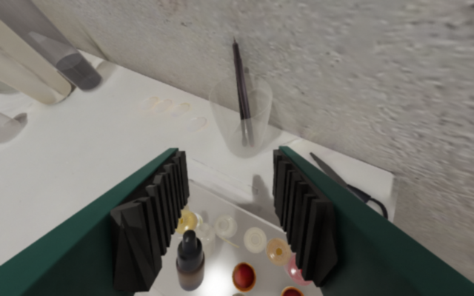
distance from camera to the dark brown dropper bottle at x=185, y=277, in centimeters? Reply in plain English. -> Measured from the camera, the dark brown dropper bottle at x=185, y=277 is 16.2 centimeters away.
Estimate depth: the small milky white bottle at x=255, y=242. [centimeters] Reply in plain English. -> The distance from the camera to the small milky white bottle at x=255, y=242 is 20.8 centimeters.
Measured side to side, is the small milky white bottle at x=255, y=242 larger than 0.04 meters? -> nope
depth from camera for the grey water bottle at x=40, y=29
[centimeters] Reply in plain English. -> In this image, the depth of the grey water bottle at x=40, y=29 is roughly 27.7 centimeters.
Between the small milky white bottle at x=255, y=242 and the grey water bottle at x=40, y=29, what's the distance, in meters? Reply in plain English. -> Going straight from the small milky white bottle at x=255, y=242 to the grey water bottle at x=40, y=29 covers 0.467 meters.
